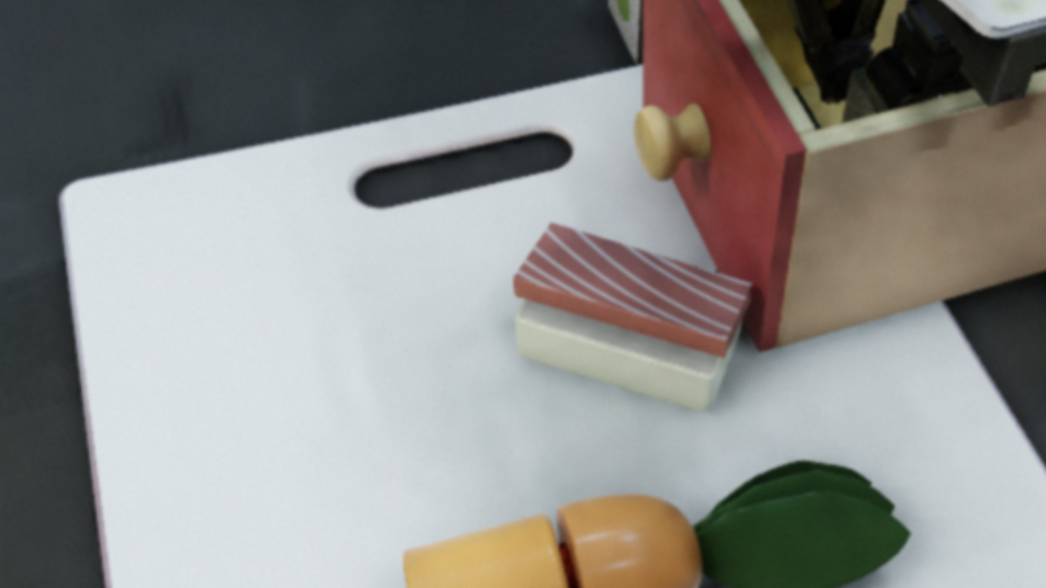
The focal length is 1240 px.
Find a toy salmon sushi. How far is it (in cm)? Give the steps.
Location: (669, 304)
Edge pixels: (526, 257), (740, 320)
Span in the image = √((740 - 526)² + (320 - 257)²) = 223 px
Real span ≈ 6.9 cm
Depth = focal length × real span / span in the image = 1240 × 6.9 / 223 = 38.4 cm
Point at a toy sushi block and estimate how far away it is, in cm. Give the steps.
Location: (595, 346)
Edge pixels: (517, 344), (725, 368)
Span in the image = √((725 - 517)² + (368 - 344)²) = 209 px
Real span ≈ 6.7 cm
Depth = focal length × real span / span in the image = 1240 × 6.7 / 209 = 39.8 cm
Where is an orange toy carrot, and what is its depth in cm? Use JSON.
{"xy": [772, 532], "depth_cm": 33.9}
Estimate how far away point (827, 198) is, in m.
0.350
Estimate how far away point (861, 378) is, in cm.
40.2
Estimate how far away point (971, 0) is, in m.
0.298
